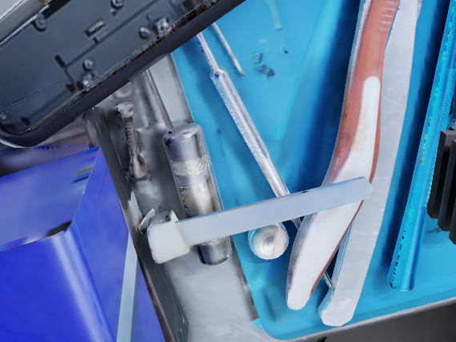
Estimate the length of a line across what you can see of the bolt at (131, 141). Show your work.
Physical size ≈ 2.3 cm
Opposite edges: (124, 102), (139, 178)
Size in pixels = √((139 − 124)² + (178 − 102)²) = 77 px
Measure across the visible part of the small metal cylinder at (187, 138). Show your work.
Physical size ≈ 1.2 cm
Opposite edges: (163, 145), (203, 134)
Size in pixels = √((203 − 163)² + (145 − 134)²) = 41 px
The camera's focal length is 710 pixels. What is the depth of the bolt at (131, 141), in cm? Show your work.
Distance from the camera = focal length × physical size ÷ size in pixels = 710 × 2.3 ÷ 77 = 21.2 cm
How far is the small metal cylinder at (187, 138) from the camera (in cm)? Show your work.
Distance from the camera = focal length × physical size ÷ size in pixels = 710 × 1.2 ÷ 41 = 20.8 cm
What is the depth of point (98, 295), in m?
0.144
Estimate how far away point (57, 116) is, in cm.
17.9
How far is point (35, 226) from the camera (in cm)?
14.3
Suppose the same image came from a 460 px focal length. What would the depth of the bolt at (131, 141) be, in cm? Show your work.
Distance from the camera = focal length × physical size ÷ size in pixels = 460 × 2.3 ÷ 77 = 13.7 cm
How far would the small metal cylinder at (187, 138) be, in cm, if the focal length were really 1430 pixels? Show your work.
Distance from the camera = focal length × physical size ÷ size in pixels = 1430 × 1.2 ÷ 41 = 41.9 cm
